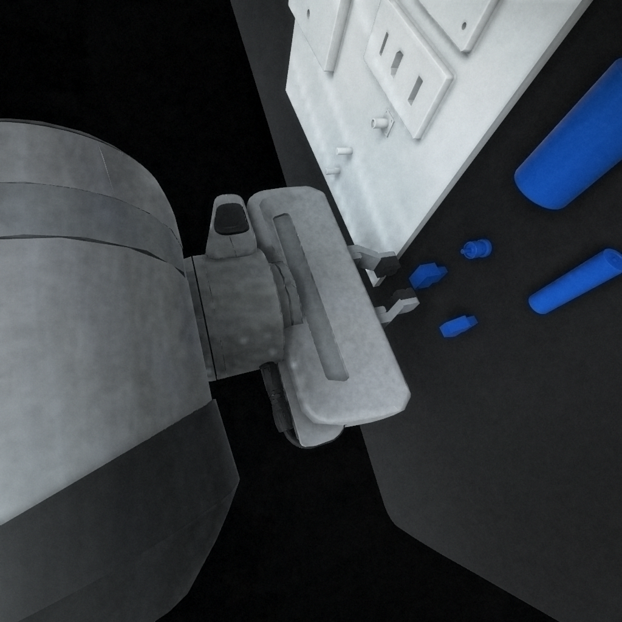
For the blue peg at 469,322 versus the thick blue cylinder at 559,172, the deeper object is the blue peg.
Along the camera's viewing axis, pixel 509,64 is 20 centimeters out.
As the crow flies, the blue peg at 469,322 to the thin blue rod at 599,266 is 10 centimeters.
